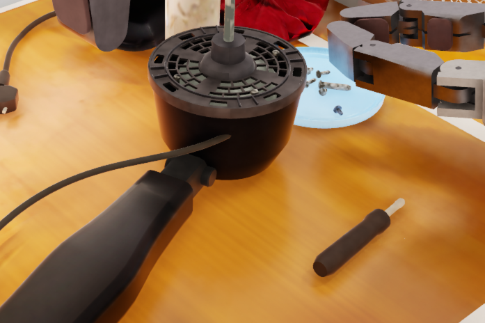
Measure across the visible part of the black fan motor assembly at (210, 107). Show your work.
Physical span: about 13.5 cm
Opposite edges: (167, 147), (285, 40)
Span in pixels = sqrt((285 - 167)^2 + (147 - 40)^2) = 159 px
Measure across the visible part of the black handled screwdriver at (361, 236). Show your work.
Physical span: about 1.7 cm
Opposite edges: (353, 227), (367, 244)
Span in pixels = sqrt((367 - 353)^2 + (244 - 227)^2) = 22 px
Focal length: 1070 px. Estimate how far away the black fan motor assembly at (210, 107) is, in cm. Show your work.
Depth = focal length * physical span / span in pixels = 1070 * 13.5 / 159 = 90.8 cm
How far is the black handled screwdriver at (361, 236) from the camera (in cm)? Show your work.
Depth = focal length * physical span / span in pixels = 1070 * 1.7 / 22 = 82.7 cm
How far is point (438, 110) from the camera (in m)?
0.848
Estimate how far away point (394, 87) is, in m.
0.875
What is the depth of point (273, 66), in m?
0.860
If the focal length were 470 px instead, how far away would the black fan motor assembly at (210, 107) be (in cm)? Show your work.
Depth = focal length * physical span / span in pixels = 470 * 13.5 / 159 = 39.9 cm
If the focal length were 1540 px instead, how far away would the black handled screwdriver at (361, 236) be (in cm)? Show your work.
Depth = focal length * physical span / span in pixels = 1540 * 1.7 / 22 = 119.0 cm
